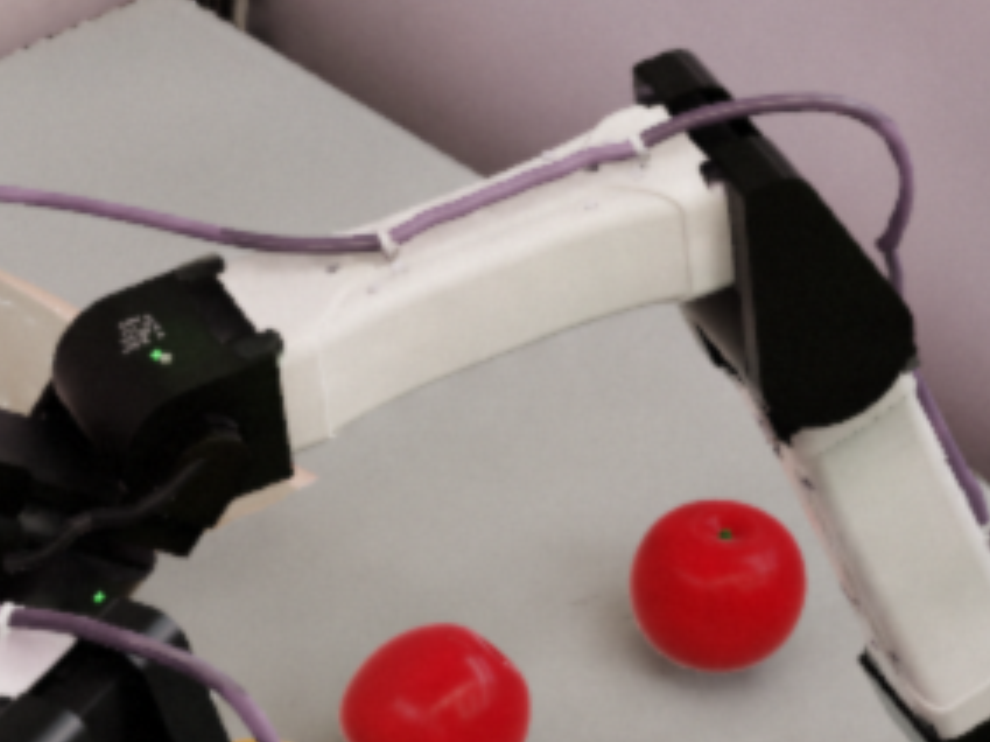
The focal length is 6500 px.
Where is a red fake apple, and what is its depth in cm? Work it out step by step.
Location: (715, 575)
Endpoints: (630, 586), (807, 586)
Span in pixels = 807 − 630 = 177 px
Actual span ≈ 7.5 cm
Depth = focal length × actual span / span in pixels = 6500 × 7.5 / 177 = 275.4 cm
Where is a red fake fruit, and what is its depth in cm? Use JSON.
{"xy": [428, 729], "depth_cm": 269.9}
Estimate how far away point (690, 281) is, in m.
2.361
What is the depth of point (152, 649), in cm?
205.7
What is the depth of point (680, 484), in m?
2.939
